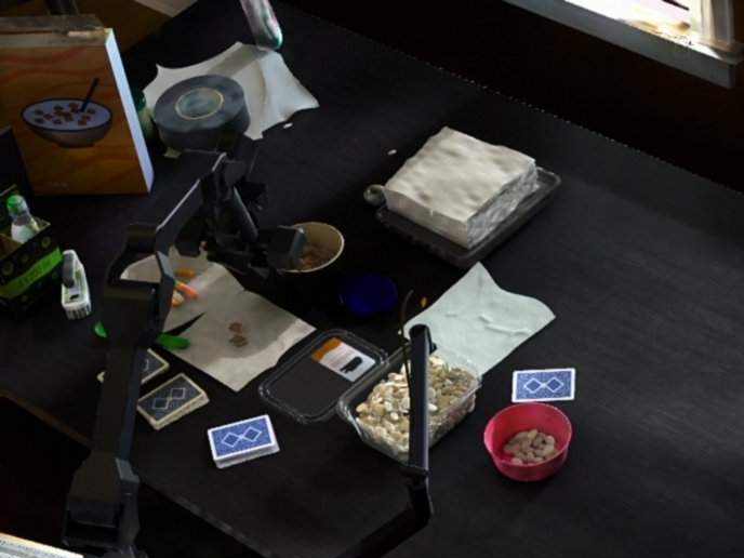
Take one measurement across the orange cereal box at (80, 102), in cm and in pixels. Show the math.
True size ≈ 20.0 cm
Edges: (11, 123), (129, 88)
Size in the image = √((129 - 11)² + (123 - 88)²) = 123 px
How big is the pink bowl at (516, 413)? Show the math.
True size ≈ 11.6 cm
Edges: (484, 441), (568, 441)
Size in the image = 568 - 484 = 84 px
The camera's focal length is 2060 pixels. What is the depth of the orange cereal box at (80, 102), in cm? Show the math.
Distance = focal length × true size / size in the image = 2060 × 20.0 / 123 = 335.0 cm
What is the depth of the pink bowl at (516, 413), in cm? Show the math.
Distance = focal length × true size / size in the image = 2060 × 11.6 / 84 = 284.5 cm
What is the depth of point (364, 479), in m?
2.830
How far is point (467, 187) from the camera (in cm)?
312.1
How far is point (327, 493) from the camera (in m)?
2.818
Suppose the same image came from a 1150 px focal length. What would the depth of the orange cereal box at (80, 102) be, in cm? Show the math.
Distance = focal length × true size / size in the image = 1150 × 20.0 / 123 = 187.0 cm
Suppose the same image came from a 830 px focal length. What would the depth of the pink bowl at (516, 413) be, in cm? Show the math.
Distance = focal length × true size / size in the image = 830 × 11.6 / 84 = 114.6 cm
